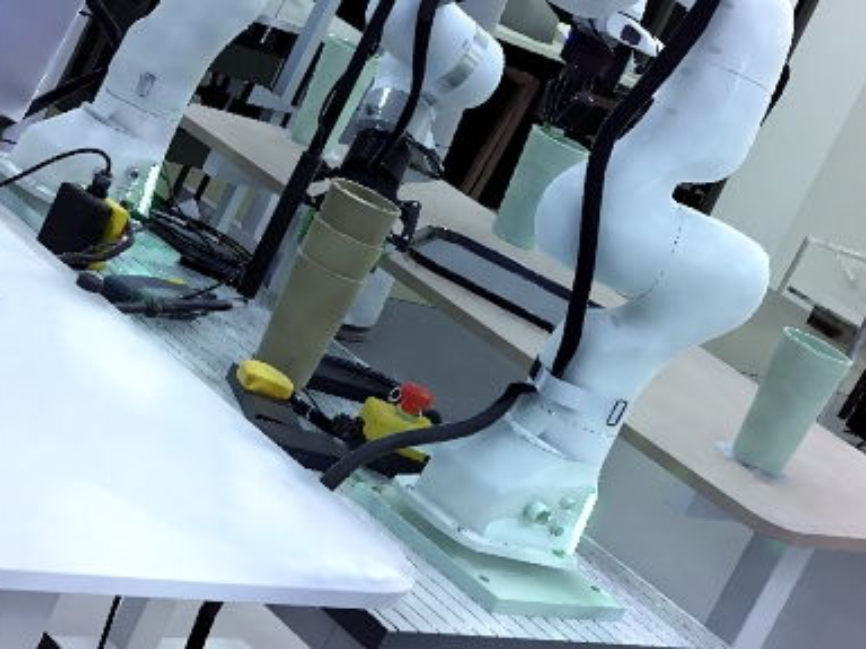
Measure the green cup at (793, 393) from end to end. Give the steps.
Actual span ≈ 17.5 cm
Endpoints: (756, 468), (820, 340)
Span in pixels = √((820 - 756)² + (468 - 340)²) = 143 px
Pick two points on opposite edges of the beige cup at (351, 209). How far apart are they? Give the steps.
Actual span ≈ 8.6 cm
Endpoints: (324, 196), (392, 229)
Span in pixels = √((392 - 324)² + (229 - 196)²) = 76 px
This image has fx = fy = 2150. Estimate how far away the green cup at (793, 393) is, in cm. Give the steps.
Depth = focal length · actual span / span in pixels = 2150 · 17.5 / 143 = 263.1 cm
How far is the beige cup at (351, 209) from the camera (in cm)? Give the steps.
Depth = focal length · actual span / span in pixels = 2150 · 8.6 / 76 = 243.3 cm
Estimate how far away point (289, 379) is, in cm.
248.7
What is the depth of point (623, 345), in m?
2.210
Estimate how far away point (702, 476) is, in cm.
239.3
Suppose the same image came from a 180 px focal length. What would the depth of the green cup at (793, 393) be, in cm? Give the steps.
Depth = focal length · actual span / span in pixels = 180 · 17.5 / 143 = 22.0 cm
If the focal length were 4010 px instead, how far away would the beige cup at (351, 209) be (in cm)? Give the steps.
Depth = focal length · actual span / span in pixels = 4010 · 8.6 / 76 = 453.8 cm
